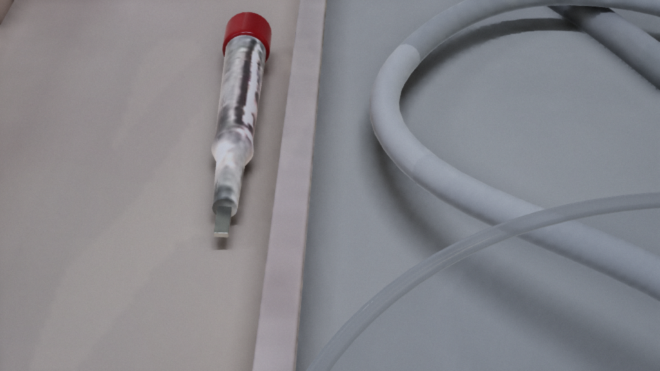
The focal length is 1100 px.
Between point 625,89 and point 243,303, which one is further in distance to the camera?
point 625,89

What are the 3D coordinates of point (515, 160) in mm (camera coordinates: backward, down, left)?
(-264, -6, -44)

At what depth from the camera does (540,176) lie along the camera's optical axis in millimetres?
260

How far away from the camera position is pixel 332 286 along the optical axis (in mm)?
222

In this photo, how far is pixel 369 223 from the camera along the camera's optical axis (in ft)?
0.79

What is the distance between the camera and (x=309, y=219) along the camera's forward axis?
23.9cm

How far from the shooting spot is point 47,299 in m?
0.21

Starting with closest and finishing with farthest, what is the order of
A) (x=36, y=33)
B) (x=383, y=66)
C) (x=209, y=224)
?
1. (x=209, y=224)
2. (x=383, y=66)
3. (x=36, y=33)

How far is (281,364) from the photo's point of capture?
0.542ft

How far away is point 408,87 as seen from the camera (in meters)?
0.29

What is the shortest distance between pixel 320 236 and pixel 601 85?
10.4 cm

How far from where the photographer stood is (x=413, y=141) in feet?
0.76

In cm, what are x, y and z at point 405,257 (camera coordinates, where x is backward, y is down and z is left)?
(-23.1, 1.5, -1.6)

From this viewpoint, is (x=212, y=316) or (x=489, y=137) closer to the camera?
(x=212, y=316)

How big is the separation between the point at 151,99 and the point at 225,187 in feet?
0.16

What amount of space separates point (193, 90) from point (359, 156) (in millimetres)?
46
